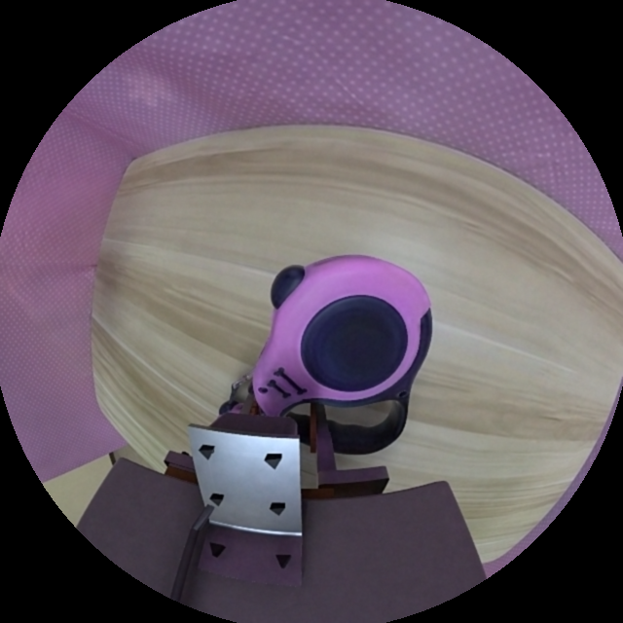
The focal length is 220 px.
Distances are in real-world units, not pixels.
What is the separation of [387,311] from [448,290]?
115 millimetres

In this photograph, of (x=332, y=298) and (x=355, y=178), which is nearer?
(x=332, y=298)

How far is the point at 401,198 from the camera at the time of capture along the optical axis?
0.556 feet

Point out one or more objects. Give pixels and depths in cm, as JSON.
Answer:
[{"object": "pink retractable leash", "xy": [365, 344], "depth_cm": 9.2}]

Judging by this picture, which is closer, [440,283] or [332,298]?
[332,298]

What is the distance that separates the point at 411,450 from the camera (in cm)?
17.2

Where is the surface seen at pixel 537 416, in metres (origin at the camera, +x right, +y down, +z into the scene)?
(0.253, 0.117, 0.132)

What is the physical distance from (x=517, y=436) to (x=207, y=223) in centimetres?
43.0

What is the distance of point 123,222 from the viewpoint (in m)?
0.277

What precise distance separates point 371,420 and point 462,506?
202 mm

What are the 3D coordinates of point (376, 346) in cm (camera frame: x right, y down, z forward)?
(2.8, 1.5, 9.3)

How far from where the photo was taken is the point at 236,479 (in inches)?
1.60

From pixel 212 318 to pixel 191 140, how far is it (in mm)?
285

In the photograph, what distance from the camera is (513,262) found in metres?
0.143

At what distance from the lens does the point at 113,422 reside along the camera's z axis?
12.50 inches

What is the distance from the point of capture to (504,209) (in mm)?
142

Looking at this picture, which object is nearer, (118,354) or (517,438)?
(517,438)

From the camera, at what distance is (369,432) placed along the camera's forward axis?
13.4 cm
